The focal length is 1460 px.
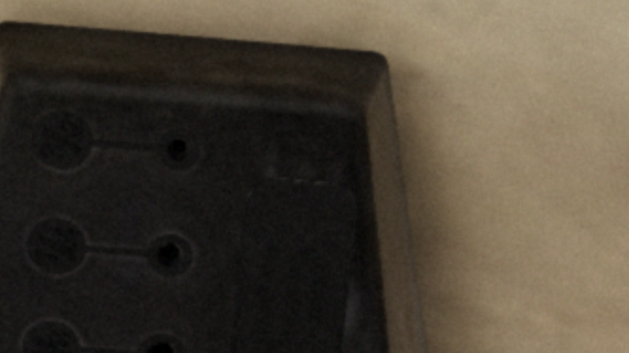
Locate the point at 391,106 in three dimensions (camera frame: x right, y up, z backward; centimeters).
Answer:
(1.1, 1.0, -21.5)

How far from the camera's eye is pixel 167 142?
20.1cm

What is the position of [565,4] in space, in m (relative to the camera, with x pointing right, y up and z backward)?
(0.035, 0.024, -0.207)

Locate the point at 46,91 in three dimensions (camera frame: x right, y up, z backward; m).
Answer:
(-0.037, 0.012, -0.197)

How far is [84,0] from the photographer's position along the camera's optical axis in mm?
206

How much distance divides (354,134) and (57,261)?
0.046 m

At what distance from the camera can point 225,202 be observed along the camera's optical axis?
20.4cm

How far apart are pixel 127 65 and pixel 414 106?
0.044 metres

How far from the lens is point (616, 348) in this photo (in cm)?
24.0

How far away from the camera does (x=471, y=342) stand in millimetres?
239

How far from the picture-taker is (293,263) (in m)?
0.208

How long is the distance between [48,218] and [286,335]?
0.126 ft

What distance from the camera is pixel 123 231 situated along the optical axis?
20.6 cm

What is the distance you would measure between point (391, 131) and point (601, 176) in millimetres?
33

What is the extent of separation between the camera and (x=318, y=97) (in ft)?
0.656

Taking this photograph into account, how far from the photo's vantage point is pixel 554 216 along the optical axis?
0.226 m
